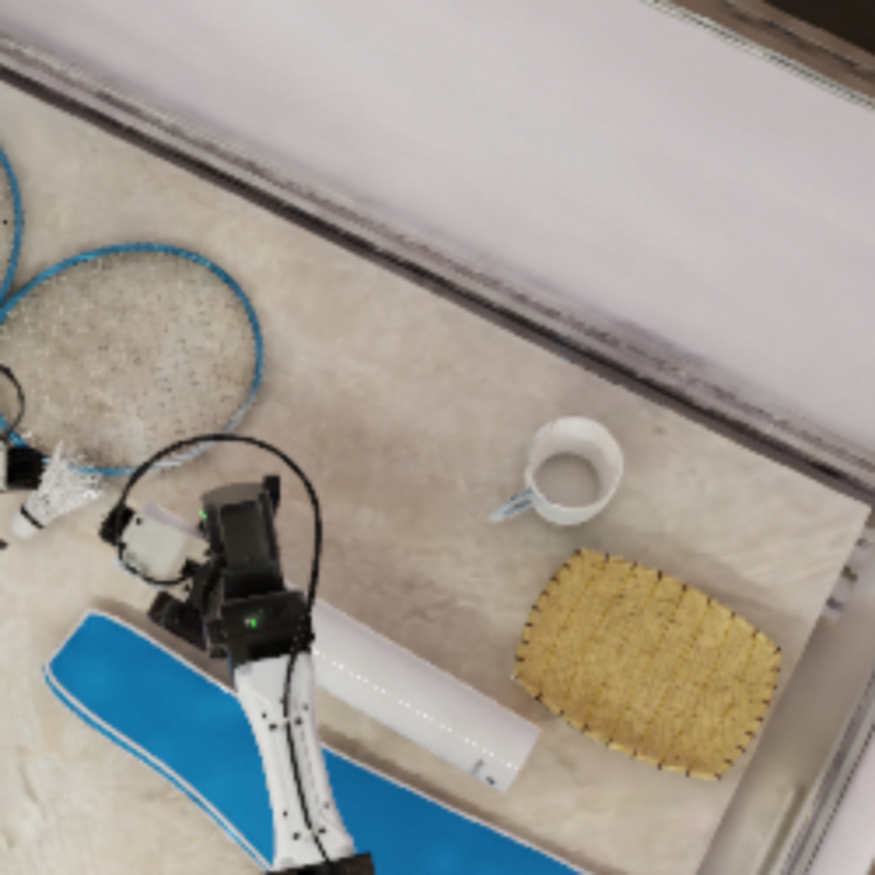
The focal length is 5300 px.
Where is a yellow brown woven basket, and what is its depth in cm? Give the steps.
Position in the image: (708, 729)
Endpoints: (532, 607), (758, 720)
Apparent size = sqrt((758 - 532)^2 + (720 - 607)^2) = 253 px
Physical size ≈ 21.9 cm
Depth = focal length * physical size / apparent size = 5300 * 21.9 / 253 = 458.8 cm
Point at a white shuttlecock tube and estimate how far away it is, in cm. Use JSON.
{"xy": [484, 736], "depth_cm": 450.8}
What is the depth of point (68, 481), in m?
4.602
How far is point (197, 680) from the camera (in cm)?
456.4
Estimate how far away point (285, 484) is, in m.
4.623
